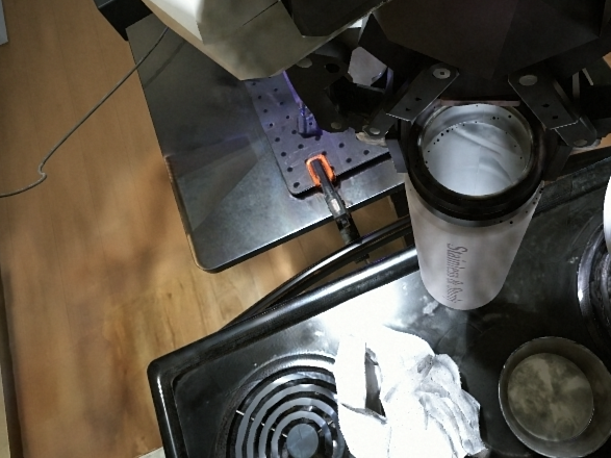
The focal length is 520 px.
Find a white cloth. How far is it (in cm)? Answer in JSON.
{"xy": [422, 417], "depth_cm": 46.7}
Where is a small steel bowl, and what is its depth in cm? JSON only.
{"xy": [553, 382], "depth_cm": 54.4}
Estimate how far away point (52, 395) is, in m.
1.54
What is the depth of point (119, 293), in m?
1.63
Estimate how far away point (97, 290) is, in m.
1.64
